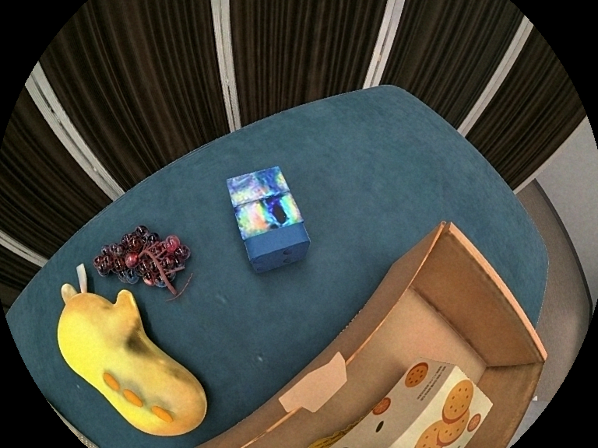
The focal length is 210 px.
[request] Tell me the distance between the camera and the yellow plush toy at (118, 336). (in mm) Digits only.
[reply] 127
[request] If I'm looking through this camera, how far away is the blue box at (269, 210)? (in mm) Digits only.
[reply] 204
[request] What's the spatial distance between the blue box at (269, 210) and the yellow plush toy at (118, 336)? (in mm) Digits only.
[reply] 199
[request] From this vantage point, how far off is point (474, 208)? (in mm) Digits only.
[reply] 314
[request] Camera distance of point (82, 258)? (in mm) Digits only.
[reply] 212
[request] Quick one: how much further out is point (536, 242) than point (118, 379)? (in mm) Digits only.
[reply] 205
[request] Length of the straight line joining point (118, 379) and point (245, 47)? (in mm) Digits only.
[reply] 762
